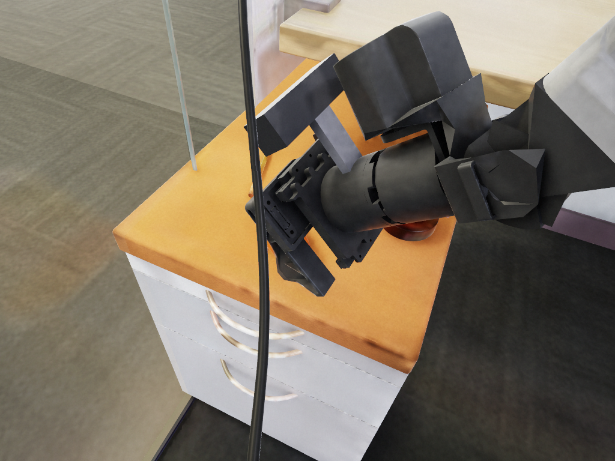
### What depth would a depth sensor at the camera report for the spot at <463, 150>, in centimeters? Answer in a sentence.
The distance between the lens and the spot at <463, 150> is 22.9cm.

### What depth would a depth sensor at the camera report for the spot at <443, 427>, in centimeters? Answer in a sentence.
The distance between the lens and the spot at <443, 427> is 90.7cm.

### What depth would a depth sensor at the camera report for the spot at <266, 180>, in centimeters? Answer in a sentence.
The distance between the lens and the spot at <266, 180> is 59.2cm.

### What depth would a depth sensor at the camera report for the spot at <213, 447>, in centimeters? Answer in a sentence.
The distance between the lens and the spot at <213, 447> is 85.2cm.

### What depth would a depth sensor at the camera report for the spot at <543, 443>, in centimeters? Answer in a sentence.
The distance between the lens and the spot at <543, 443> is 89.6cm.

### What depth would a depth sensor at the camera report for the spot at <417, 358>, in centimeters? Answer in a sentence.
The distance between the lens and the spot at <417, 358> is 41.8cm.

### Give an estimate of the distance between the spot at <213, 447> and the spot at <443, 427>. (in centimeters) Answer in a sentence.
Between the spot at <213, 447> and the spot at <443, 427>, the distance is 50.2cm.

